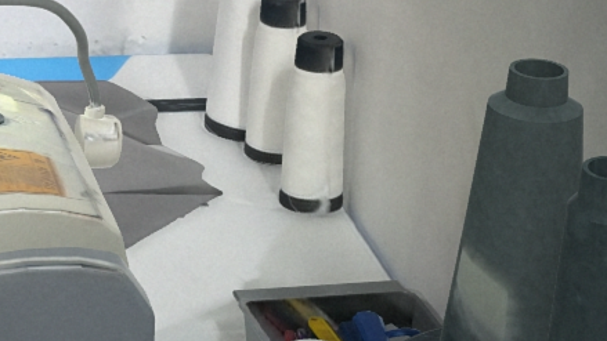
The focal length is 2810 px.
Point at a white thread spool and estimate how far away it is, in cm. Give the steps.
Location: (320, 160)
Opposite edges: (310, 213), (314, 30)
Span in the image = √((314 − 310)² + (213 − 30)²) = 183 px
Real span ≈ 13.6 cm
Depth = focal length × real span ÷ span in the image = 2810 × 13.6 ÷ 183 = 208.8 cm
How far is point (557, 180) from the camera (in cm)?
145.5
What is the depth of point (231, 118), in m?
2.201
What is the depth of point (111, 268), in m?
1.448
